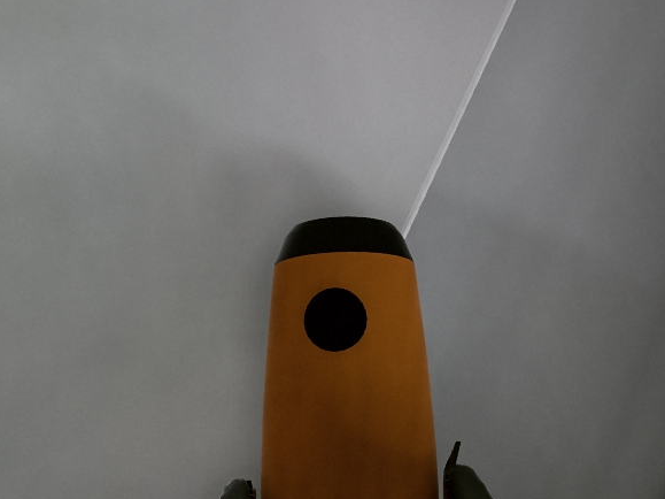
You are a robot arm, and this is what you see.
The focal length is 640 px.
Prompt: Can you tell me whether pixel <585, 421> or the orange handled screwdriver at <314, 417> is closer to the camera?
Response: orange handled screwdriver at <314, 417>

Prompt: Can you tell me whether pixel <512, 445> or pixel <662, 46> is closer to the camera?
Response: pixel <512, 445>

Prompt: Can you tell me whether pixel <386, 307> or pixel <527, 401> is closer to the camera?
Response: pixel <386, 307>

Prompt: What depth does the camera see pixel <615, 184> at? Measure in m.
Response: 0.291

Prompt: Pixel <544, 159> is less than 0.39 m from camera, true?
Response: Yep.

